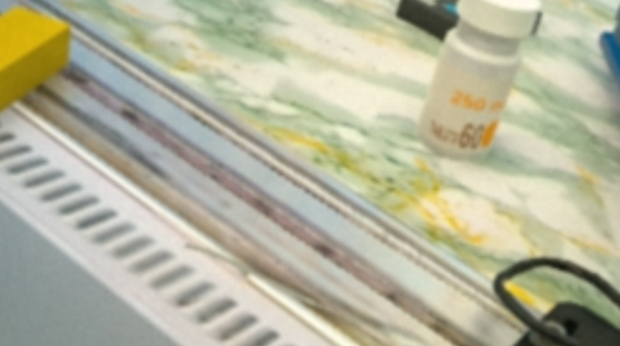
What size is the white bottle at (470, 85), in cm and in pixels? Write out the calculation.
Physical size ~ 6.9 cm
Edge pixels: (447, 157), (488, 33)
Size in pixels = sqrt((488 - 447)**2 + (157 - 33)**2) = 131 px
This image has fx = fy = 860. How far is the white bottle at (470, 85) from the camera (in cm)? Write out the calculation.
Distance from the camera = focal length * physical size / size in pixels = 860 * 6.9 / 131 = 45.3 cm
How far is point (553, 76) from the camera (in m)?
0.589
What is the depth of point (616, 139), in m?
0.533
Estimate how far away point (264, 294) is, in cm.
32.8
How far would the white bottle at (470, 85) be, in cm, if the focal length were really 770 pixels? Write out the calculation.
Distance from the camera = focal length * physical size / size in pixels = 770 * 6.9 / 131 = 40.6 cm
